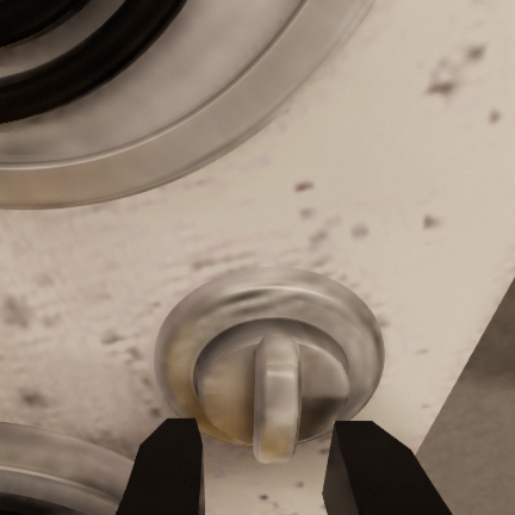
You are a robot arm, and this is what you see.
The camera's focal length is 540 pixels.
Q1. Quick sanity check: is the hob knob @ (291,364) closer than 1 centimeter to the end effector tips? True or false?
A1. False.

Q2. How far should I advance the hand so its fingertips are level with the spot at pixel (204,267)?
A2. Approximately 2.3 centimeters.

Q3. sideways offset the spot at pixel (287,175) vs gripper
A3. Right by 0.3 centimeters.

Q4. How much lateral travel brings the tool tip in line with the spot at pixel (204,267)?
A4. Left by 1.3 centimeters.

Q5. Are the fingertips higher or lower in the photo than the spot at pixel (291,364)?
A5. Lower.

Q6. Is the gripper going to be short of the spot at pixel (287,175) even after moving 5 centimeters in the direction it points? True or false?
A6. False.

